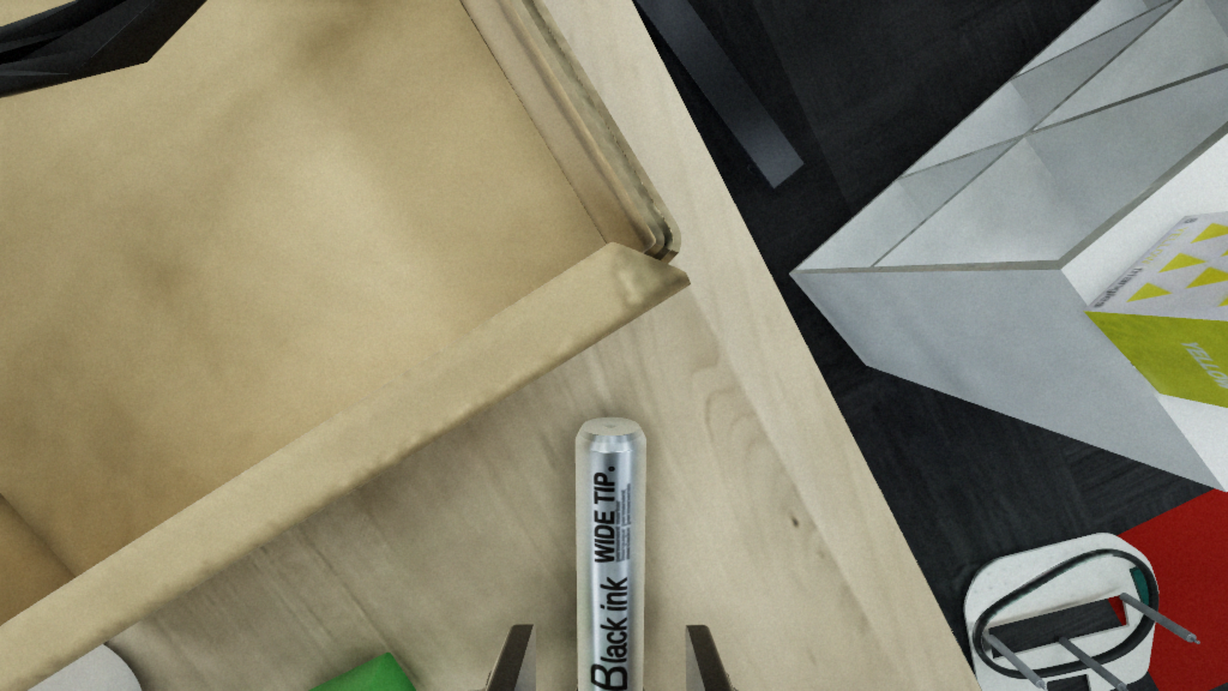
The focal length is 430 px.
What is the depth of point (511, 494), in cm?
14.2
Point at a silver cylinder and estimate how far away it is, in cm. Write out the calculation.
Location: (605, 508)
Endpoints: (577, 554), (644, 554)
Size in the image = 644 - 577 = 67 px
Physical size ≈ 2.0 cm
Distance from the camera = focal length * physical size / size in the image = 430 * 2.0 / 67 = 12.8 cm
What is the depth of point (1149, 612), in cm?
104.4
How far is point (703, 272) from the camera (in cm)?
13.1
